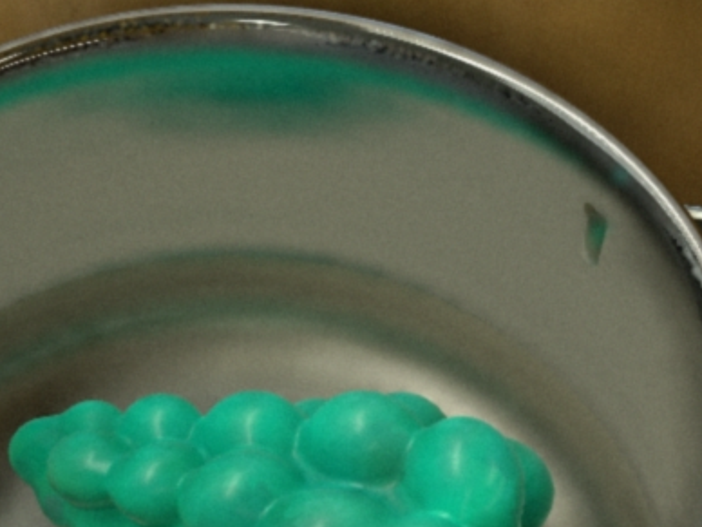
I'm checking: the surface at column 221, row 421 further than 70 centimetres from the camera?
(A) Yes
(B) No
B
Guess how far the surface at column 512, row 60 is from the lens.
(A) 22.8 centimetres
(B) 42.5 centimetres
B
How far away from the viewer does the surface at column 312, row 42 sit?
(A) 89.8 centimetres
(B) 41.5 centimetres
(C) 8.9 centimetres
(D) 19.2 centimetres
B
